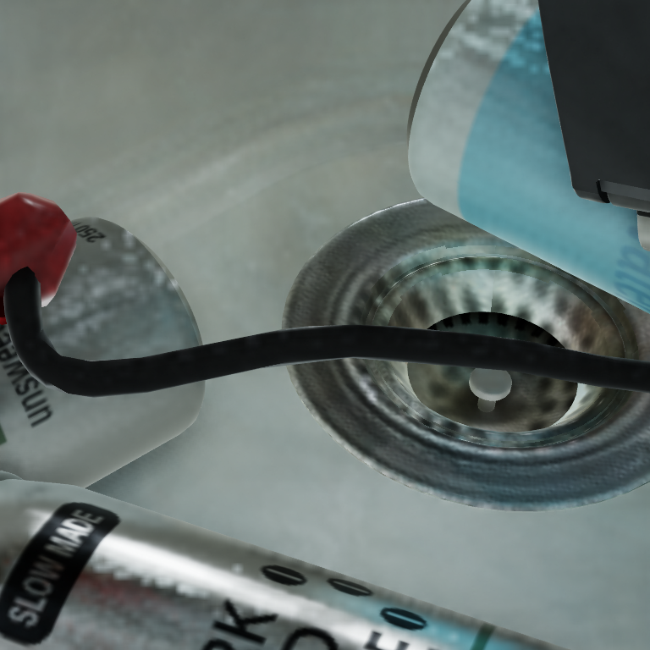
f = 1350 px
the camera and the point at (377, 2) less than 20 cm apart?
nope

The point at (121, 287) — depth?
Maybe 29.1 cm.

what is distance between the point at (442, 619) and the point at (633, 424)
It's about 12.9 cm.

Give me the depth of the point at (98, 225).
The camera is 30.3 cm from the point at (98, 225).

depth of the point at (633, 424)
I'd estimate 34.6 cm.

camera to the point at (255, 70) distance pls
Depth: 39.1 cm.

